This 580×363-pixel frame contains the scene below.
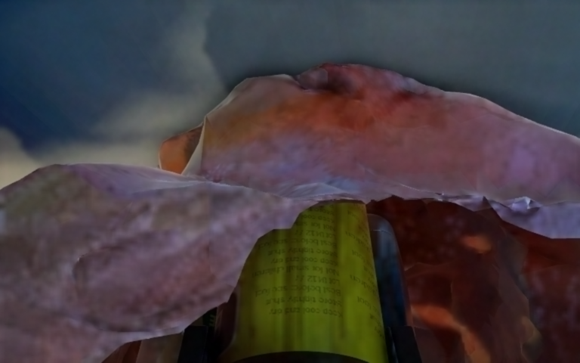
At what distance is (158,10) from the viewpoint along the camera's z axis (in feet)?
0.47

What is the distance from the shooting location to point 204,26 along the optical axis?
0.15 meters

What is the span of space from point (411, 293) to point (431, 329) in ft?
0.12

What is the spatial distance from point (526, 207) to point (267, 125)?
0.07 m

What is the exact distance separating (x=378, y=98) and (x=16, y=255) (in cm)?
11.2

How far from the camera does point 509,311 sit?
0.20 m

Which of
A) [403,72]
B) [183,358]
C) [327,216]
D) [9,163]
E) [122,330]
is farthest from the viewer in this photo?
[9,163]

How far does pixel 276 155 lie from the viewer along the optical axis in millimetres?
128

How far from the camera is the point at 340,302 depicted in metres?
0.12

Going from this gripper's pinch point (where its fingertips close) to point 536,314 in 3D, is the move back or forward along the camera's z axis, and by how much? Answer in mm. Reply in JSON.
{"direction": "forward", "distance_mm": 28}

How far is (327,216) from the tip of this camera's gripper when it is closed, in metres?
0.04

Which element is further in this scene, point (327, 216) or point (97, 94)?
point (97, 94)

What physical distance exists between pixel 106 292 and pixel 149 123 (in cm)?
10.9

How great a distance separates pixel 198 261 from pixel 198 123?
0.330 feet

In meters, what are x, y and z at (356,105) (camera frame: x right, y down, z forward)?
(0.021, -0.024, 0.144)

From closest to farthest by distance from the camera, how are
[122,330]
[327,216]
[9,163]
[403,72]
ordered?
1. [122,330]
2. [327,216]
3. [403,72]
4. [9,163]

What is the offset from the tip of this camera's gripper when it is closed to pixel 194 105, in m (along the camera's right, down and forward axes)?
(-0.038, -0.075, 0.036)

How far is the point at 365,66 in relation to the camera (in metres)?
0.15

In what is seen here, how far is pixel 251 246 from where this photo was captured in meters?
0.09

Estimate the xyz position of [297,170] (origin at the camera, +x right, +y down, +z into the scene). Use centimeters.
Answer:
(0.2, -0.3, 12.4)

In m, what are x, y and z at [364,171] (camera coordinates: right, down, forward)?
(0.019, -0.003, 0.116)

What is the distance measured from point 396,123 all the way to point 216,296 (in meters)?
0.08

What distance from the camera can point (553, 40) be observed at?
147 mm

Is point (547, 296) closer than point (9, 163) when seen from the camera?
Yes

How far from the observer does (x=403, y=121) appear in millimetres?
142

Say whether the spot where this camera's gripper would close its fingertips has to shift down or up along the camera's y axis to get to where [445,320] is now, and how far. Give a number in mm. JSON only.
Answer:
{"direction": "down", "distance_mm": 30}

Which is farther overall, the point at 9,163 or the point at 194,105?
the point at 9,163
